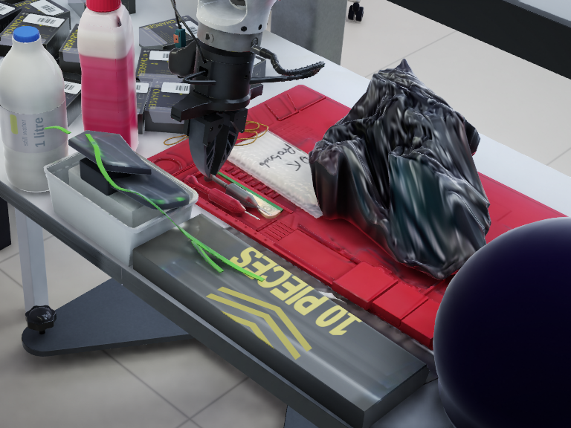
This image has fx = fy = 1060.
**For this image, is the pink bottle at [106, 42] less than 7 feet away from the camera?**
yes

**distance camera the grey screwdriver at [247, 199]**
about 4.3 feet

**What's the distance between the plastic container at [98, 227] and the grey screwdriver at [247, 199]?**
about 0.6 feet

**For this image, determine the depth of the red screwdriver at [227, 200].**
about 4.3 feet

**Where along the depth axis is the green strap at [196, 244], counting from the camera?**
about 3.9 feet

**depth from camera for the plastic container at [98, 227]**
about 4.0 feet

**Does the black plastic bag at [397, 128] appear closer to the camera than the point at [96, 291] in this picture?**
yes

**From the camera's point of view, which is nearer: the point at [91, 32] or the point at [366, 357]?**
the point at [366, 357]

